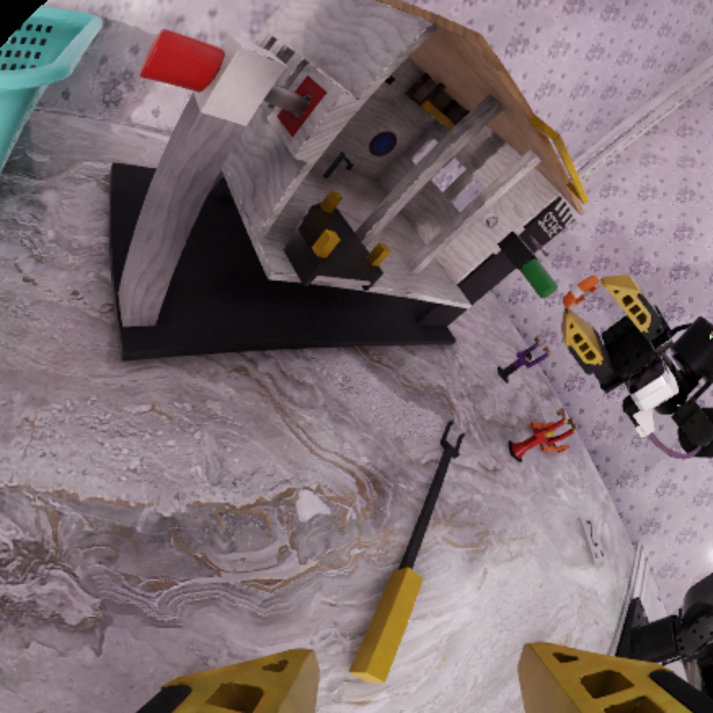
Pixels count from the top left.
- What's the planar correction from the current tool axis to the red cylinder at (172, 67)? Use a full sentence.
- In the gripper frame, pointing the fingers straight at the red cylinder at (172, 67) calls for a shift of 7.9 centimetres left and 17.5 centimetres up.
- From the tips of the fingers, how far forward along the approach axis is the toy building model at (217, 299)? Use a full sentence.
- The forward offset of the toy building model at (217, 299) from the gripper's fingertips along the approach axis is 15.6 centimetres.
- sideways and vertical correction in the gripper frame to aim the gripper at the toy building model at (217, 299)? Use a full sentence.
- In the gripper's frame, pointing the fingers straight at the toy building model at (217, 299) calls for a shift of 12.3 centimetres left and 10.0 centimetres up.
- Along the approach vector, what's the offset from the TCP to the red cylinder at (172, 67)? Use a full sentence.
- Measured along the approach axis, the fingertips are short of the red cylinder at (172, 67) by 2.6 centimetres.
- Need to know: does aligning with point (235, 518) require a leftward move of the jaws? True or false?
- true
